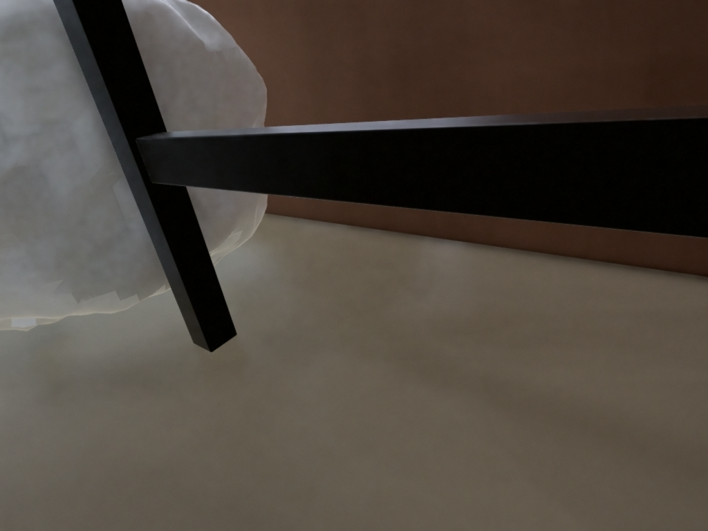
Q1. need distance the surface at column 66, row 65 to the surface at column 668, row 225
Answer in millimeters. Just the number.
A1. 343

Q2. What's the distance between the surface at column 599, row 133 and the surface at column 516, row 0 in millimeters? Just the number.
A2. 284

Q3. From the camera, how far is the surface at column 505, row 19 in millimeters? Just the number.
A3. 334

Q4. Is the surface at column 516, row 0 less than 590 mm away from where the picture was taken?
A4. Yes.

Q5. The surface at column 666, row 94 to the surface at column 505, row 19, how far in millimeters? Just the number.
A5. 134

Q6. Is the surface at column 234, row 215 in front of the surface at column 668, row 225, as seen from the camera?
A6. No.

